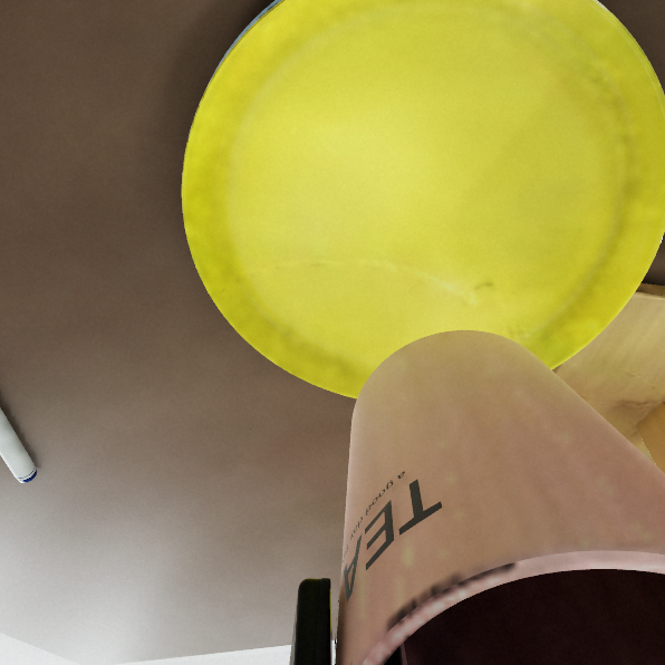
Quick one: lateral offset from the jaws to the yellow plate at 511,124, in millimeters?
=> right: 59 millimeters
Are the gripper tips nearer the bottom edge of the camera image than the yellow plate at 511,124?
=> yes
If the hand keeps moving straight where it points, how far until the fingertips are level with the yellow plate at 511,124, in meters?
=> around 0.098 meters
